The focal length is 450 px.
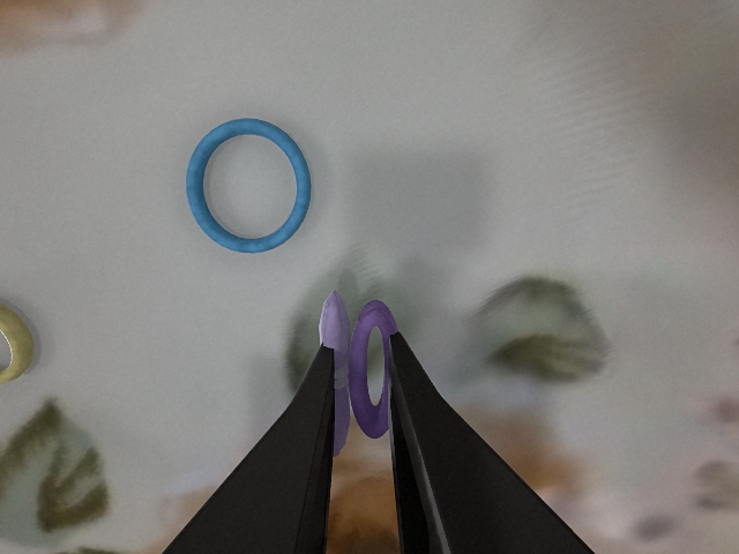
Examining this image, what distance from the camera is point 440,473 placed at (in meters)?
0.073

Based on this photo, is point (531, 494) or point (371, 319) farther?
point (371, 319)

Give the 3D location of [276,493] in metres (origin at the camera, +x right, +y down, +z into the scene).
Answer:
(-0.015, 0.034, 0.072)

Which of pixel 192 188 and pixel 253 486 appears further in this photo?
pixel 192 188

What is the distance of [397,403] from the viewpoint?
4.12 inches

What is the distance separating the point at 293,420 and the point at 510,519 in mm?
44

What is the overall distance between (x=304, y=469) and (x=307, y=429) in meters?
0.011

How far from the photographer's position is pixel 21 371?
0.151 meters

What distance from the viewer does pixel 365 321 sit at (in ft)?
0.400

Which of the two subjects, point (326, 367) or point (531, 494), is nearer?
point (531, 494)

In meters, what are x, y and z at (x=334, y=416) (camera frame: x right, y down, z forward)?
(-0.010, 0.038, 0.122)

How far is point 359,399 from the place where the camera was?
126mm

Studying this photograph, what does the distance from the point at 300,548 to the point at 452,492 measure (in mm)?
24

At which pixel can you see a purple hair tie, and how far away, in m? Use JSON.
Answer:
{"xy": [365, 413], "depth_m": 0.127}

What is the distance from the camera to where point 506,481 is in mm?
71

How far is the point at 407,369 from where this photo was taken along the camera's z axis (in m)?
0.104

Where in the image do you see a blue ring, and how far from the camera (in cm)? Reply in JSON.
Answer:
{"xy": [210, 222], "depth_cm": 14.1}

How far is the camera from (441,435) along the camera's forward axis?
3.22 inches
